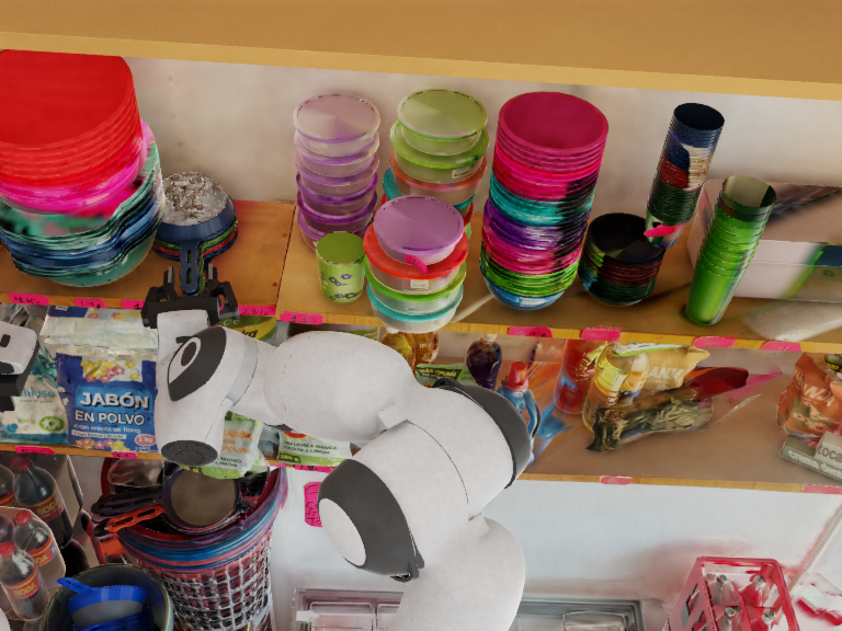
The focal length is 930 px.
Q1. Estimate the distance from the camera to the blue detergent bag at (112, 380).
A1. 1.57 meters

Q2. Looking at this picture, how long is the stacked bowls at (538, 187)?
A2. 0.32 meters

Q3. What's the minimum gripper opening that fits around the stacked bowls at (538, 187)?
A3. 0.15 meters

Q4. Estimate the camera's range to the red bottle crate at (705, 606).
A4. 2.21 meters

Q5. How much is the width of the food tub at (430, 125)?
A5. 0.13 meters

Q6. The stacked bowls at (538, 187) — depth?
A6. 1.25 meters

